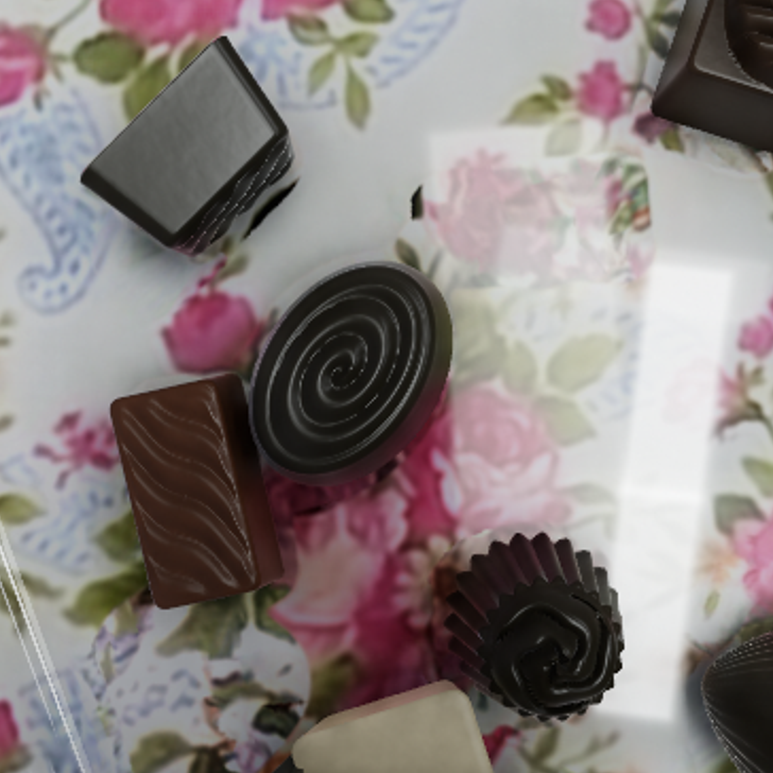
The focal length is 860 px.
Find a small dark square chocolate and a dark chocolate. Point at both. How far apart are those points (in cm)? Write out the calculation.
Small dark square chocolate: pixel (737, 41), depth: about 12.0 cm
Dark chocolate: pixel (215, 102), depth: about 11.3 cm
Difference across the image: about 7.2 cm
Depth difference = 12.0 - 11.3 = 0.7 cm
Straight-line distance = sqrt(difference across the image^2 + depth difference^2) = sqrt(7.2^2 + 0.7^2) = 7.2 cm
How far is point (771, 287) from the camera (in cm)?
13.8
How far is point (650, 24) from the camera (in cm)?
13.7
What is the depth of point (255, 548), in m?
0.129
